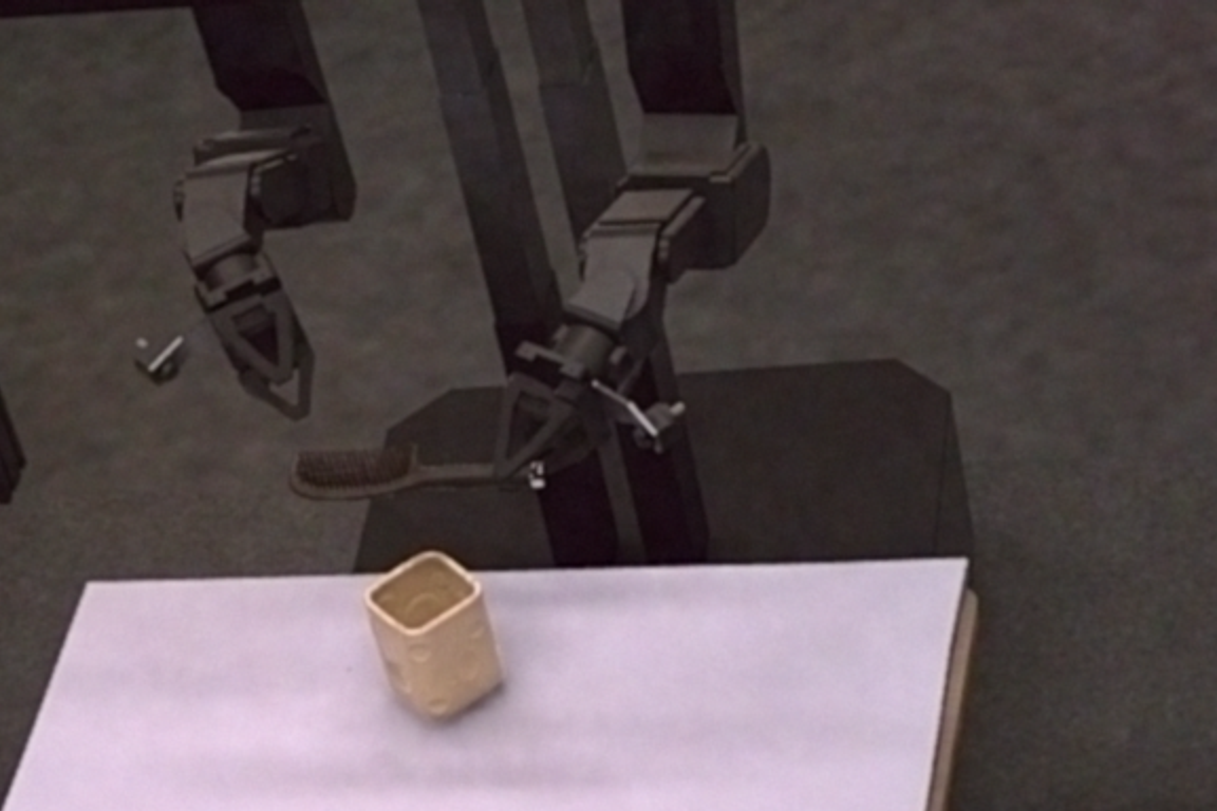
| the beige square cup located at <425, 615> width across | 0.3 feet |
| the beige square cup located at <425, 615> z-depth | 11.4 feet |
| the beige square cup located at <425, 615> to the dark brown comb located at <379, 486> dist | 0.7 feet |
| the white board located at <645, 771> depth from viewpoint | 11.0 feet |
